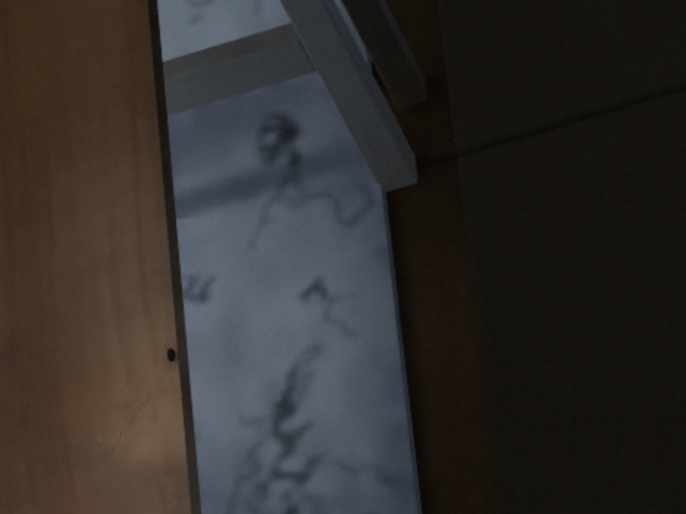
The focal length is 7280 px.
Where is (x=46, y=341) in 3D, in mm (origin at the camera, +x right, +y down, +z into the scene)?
(-180, 51, 4423)

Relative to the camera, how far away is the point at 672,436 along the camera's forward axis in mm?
5198

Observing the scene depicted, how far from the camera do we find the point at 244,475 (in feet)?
17.378

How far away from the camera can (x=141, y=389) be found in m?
4.371

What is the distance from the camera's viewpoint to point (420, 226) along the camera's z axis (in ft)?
17.746

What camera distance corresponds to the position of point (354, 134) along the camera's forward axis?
212.27 inches

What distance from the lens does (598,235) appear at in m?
5.343

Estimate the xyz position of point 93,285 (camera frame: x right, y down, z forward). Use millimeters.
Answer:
(-152, 17, 4439)

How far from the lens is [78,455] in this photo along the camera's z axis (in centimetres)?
435.5

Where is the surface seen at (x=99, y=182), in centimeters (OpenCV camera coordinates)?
(-15.1, -4.6, 449.3)

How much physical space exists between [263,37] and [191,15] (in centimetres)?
28.8

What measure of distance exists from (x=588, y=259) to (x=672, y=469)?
0.220 metres

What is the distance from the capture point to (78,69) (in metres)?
4.561

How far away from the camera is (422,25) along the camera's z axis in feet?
18.173

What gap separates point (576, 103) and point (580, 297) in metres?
0.189
